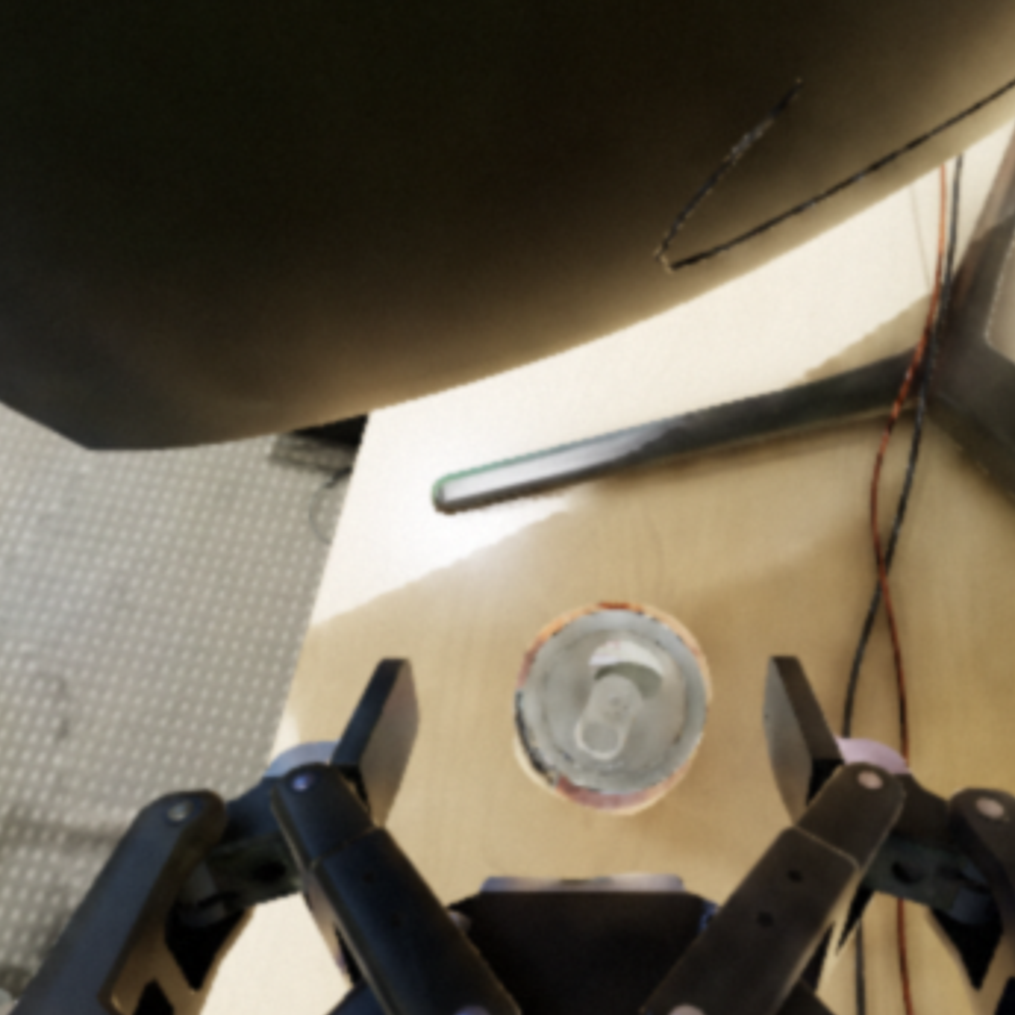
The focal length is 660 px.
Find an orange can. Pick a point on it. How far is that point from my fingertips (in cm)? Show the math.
Where the fingertips would meet: pixel (590, 661), depth ~ 17.4 cm
Orange can: pixel (586, 710), depth ~ 19.4 cm
Forward = object depth - fingertip depth = 19.4 - 17.4 = 2.0 cm
Right of the fingertips ~ -0.1 cm
Down from the fingertips ~ 1.7 cm
Straight-line distance = sqrt(forward**2 + right**2 + down**2) = sqrt(2.0**2 + (-0.1)**2 + 1.7**2) = 2.6 cm
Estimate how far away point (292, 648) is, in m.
1.100
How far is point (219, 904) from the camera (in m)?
0.114
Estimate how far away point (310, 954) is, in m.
0.279
